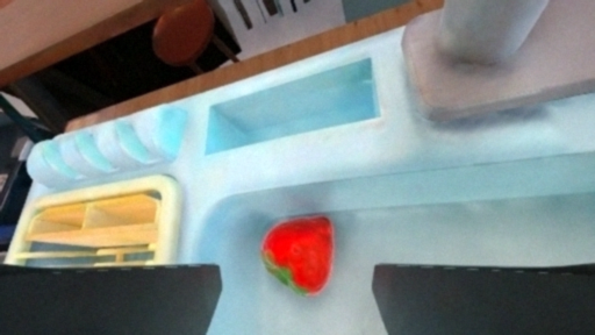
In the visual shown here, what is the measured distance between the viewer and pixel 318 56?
4.96 inches

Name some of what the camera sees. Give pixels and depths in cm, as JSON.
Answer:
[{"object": "yellow dish rack", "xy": [119, 222], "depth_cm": 15.6}, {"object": "red strawberry", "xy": [287, 243], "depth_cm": 11.8}, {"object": "stool", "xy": [178, 31], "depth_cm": 87.9}]

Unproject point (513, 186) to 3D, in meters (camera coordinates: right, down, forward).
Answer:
(0.096, 0.009, 0.108)

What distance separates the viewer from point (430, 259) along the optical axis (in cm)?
13.1

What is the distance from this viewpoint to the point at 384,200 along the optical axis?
13.1cm

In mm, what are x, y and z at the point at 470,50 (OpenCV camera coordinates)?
(60, -41, 84)

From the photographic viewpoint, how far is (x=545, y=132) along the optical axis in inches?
3.23

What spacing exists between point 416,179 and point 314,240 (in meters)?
0.056

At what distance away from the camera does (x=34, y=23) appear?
0.839 feet

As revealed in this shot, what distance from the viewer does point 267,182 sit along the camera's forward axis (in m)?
0.113

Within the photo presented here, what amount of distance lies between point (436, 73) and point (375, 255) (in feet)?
0.326

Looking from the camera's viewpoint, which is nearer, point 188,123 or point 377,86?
point 377,86

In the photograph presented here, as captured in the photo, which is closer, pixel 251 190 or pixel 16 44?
pixel 251 190

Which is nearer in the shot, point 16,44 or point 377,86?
point 377,86

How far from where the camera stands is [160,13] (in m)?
0.197

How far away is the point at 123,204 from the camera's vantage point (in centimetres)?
13.6

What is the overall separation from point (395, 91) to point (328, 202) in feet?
0.217

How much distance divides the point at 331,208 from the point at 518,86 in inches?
3.96
